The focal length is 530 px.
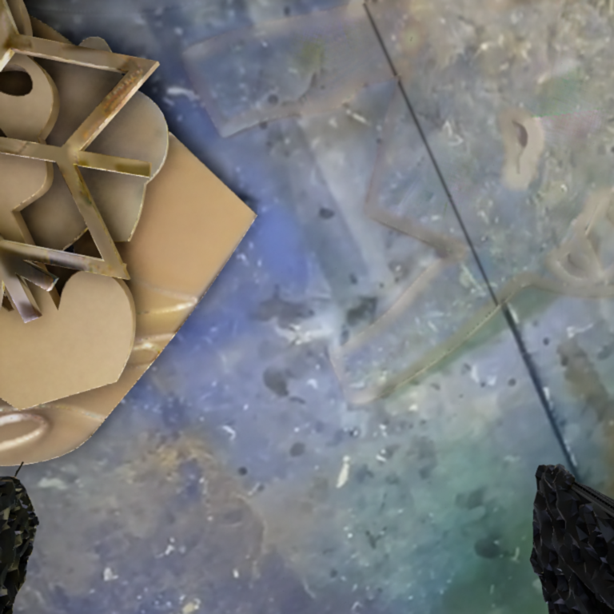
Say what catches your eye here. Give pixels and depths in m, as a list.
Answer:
- wooden snowflake (14, 260): 0.197 m

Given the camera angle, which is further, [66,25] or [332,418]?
[332,418]

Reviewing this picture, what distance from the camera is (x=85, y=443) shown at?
9.29 inches

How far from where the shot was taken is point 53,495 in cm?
23.7

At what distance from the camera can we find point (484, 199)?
0.813ft

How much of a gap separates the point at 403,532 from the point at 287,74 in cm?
22.6

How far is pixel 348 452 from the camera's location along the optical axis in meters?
0.257

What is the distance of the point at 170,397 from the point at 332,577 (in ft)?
0.410

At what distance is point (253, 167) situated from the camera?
228 millimetres

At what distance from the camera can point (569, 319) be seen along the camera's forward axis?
0.266m

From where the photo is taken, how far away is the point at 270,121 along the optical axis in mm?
227

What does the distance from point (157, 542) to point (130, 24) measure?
8.95 inches

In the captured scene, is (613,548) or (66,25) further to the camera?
(66,25)

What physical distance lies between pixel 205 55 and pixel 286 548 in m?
0.229

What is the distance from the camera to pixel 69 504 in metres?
0.239

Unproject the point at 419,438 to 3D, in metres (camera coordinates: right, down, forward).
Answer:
(0.056, 0.065, 0.263)

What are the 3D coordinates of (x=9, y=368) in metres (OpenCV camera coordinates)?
(-0.117, 0.024, 0.208)

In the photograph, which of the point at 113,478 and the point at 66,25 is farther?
the point at 113,478
